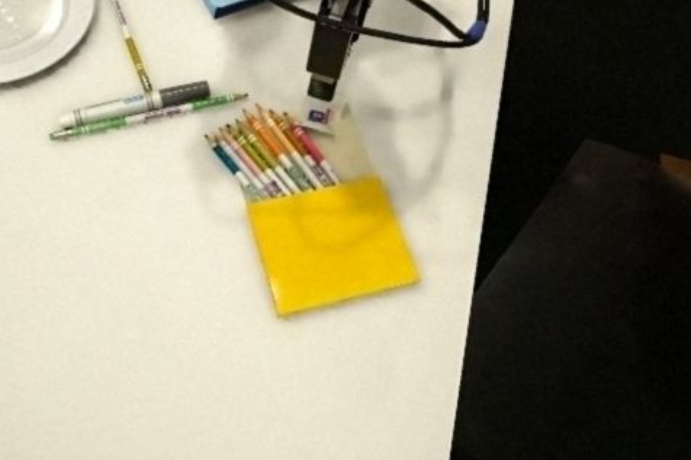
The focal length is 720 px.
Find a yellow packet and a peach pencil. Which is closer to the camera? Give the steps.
Yellow packet: pixel (333, 251), depth ≈ 58.9 cm
Peach pencil: pixel (272, 122), depth ≈ 65.1 cm
Comparison: 58.9 < 65.1
Answer: yellow packet
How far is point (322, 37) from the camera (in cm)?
51.4
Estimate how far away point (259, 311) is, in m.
0.571
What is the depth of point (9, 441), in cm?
51.2
